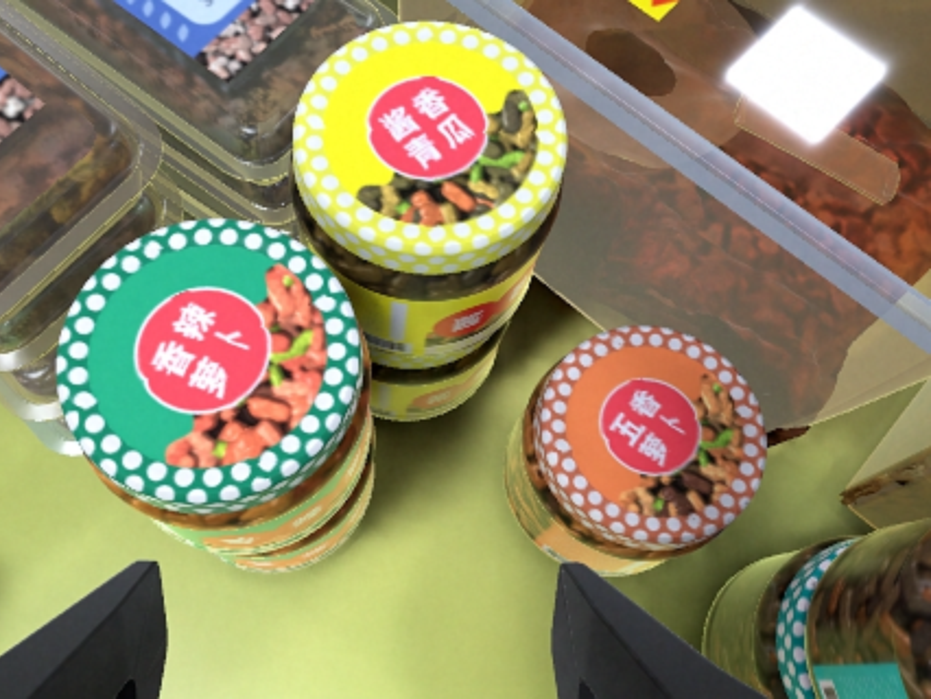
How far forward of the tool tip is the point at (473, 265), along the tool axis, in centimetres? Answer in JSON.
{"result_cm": 19.6}
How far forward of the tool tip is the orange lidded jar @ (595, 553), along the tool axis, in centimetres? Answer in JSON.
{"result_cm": 22.9}
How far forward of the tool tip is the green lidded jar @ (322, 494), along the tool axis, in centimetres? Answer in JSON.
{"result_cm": 16.4}
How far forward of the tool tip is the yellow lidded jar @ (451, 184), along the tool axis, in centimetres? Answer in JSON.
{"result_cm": 20.5}
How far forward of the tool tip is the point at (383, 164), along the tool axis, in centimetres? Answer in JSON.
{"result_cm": 21.0}
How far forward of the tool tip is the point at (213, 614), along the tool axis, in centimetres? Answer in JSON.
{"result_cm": 25.3}
